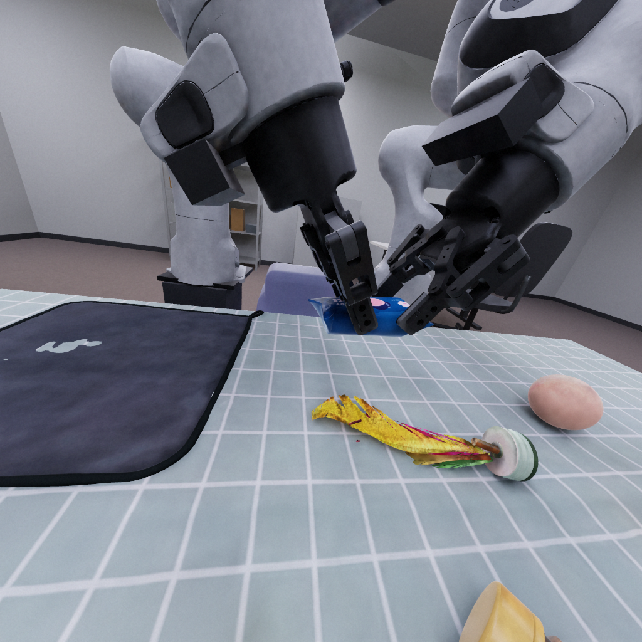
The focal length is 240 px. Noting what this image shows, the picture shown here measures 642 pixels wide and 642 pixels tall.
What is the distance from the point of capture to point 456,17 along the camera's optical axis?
1.401 feet

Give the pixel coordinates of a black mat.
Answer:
(135, 427)

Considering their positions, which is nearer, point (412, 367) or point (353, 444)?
point (353, 444)

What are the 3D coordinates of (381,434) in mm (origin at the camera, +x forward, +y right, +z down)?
(224, 58, 108)

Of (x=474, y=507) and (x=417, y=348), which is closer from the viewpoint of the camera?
(x=474, y=507)

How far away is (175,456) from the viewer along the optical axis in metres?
0.181

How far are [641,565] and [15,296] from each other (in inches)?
30.17

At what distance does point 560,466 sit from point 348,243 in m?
0.300

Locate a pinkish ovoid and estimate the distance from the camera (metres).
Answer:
(577, 407), 0.252 metres

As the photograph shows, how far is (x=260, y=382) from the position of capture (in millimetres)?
276

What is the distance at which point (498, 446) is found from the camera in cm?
21.0

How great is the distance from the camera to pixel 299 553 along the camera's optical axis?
143mm

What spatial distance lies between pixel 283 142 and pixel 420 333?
0.430 meters

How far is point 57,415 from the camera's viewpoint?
20.1cm

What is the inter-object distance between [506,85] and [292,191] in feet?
0.543

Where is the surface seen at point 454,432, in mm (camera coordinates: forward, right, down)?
(251, 142, 119)

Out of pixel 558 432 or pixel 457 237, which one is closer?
pixel 457 237

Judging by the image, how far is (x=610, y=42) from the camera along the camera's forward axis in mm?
169

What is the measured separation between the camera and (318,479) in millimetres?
182
